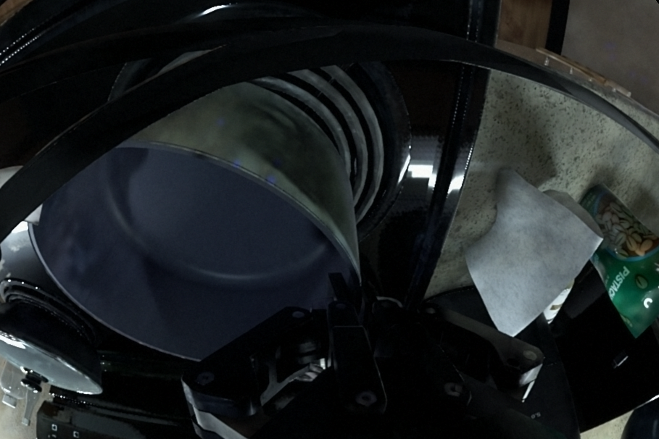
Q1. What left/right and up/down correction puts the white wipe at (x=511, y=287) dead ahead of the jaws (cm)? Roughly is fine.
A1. 19 cm to the right and 4 cm down, then it's aligned.

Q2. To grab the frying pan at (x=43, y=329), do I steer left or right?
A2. Left, as far as I can tell.

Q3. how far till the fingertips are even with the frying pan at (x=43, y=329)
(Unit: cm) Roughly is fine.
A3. About 13 cm, forward only.

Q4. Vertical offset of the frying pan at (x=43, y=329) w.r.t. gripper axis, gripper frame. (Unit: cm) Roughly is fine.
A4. 13 cm down in the tool frame.

